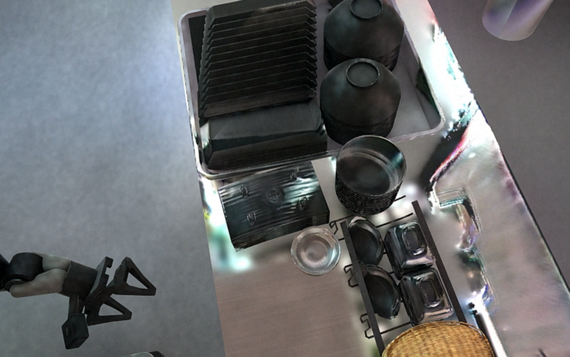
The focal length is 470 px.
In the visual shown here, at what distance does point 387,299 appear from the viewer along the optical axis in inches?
36.78

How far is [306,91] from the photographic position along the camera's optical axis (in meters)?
1.061

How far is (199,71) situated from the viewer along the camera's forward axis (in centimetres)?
117.1

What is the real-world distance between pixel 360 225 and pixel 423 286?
0.637 ft

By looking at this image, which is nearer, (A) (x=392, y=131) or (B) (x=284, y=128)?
(B) (x=284, y=128)

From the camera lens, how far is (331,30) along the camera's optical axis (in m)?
1.105

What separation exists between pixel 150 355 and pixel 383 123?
1.070 m

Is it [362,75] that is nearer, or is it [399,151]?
[399,151]

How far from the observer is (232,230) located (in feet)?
3.123

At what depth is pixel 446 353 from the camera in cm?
76.7

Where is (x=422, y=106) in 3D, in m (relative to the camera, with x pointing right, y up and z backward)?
(0.334, 0.175, -1.130)

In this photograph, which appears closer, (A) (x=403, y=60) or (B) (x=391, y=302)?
(B) (x=391, y=302)

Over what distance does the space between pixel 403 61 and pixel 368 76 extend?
0.253 metres

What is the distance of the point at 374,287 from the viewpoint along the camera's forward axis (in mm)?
945

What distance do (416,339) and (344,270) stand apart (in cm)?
21.5

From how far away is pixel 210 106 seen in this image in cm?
105.5

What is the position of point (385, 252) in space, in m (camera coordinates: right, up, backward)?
(0.211, -0.155, -0.979)

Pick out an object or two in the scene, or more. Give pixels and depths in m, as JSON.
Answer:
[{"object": "black wire rack", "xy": [377, 336], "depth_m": 0.875}, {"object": "black rectangular tray", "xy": [278, 196], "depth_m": 0.969}, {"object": "large black bowl", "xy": [353, 35], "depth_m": 1.070}, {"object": "round shallow dish", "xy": [320, 255], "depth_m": 0.974}]
